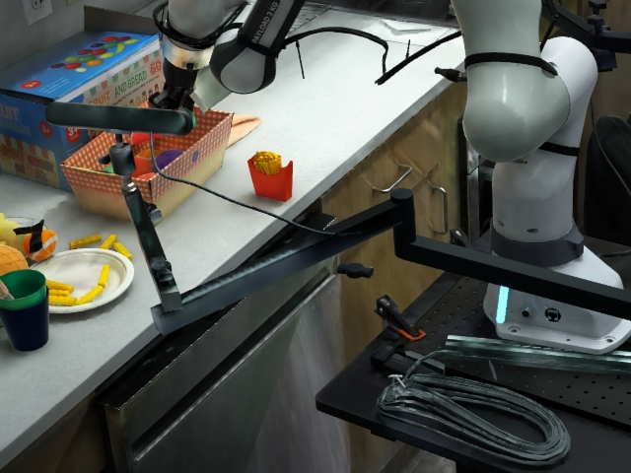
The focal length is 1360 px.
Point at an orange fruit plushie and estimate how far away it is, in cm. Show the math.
Location: (36, 249)
Opposite edges: (29, 221), (48, 256)
Size in the image = √((48 − 29)² + (256 − 221)²) = 40 px
Physical size ≈ 6.3 cm
Depth = focal length × physical size ÷ size in the image = 1360 × 6.3 ÷ 40 = 214.2 cm
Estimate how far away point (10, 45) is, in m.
2.51
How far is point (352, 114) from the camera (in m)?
2.52
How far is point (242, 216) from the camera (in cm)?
222.7
